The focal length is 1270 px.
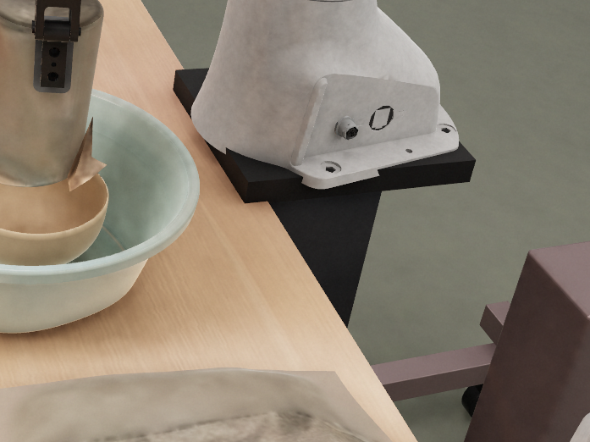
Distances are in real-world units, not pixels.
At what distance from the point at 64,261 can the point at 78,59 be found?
5.66 inches

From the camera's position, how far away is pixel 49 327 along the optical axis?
0.808 m

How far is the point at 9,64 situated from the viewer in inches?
29.60

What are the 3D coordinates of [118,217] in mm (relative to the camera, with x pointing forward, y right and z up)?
(899, -125, 3)

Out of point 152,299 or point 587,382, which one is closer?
point 152,299

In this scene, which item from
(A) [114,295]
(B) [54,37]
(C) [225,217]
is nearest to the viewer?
(B) [54,37]

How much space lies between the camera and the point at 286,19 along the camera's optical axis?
932mm

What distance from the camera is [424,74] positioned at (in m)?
1.015

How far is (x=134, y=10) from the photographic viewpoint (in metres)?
1.199

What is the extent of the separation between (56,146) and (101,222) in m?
0.073

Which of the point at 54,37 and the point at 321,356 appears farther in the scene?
the point at 321,356

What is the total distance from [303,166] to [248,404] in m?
0.280

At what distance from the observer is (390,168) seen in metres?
1.009

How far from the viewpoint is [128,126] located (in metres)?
0.896

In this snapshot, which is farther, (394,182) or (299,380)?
(394,182)

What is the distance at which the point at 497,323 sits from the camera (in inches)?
73.00

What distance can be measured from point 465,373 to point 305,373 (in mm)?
1038

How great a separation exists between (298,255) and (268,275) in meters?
0.036

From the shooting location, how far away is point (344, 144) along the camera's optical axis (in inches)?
39.45

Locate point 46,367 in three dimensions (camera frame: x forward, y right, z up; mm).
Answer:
(788, -154, -90)

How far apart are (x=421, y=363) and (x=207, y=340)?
1.005 m

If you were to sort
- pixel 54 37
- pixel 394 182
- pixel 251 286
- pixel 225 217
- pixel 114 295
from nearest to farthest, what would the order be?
pixel 54 37, pixel 114 295, pixel 251 286, pixel 225 217, pixel 394 182

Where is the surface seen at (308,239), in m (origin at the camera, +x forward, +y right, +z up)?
(1.041, 0.011, -0.015)
